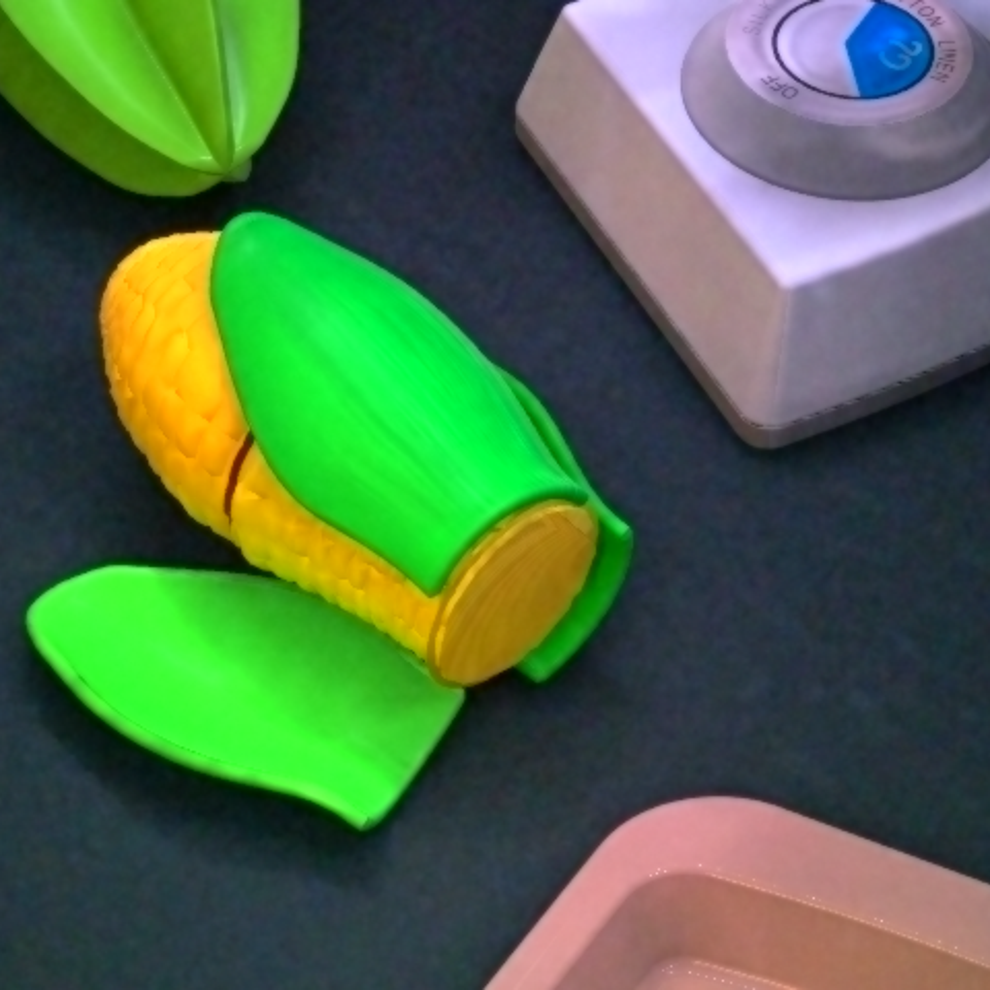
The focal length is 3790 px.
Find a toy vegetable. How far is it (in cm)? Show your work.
Position in the image: (135, 661)
Opposite edges: (41, 595), (433, 752)
Span in the image = sqrt((433 - 41)^2 + (752 - 595)^2) = 422 px
Actual span: about 5.6 cm
Depth = focal length * actual span / span in the image = 3790 * 5.6 / 422 = 50.3 cm
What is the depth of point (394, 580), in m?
0.47
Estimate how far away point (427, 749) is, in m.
0.49
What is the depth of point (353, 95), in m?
0.58
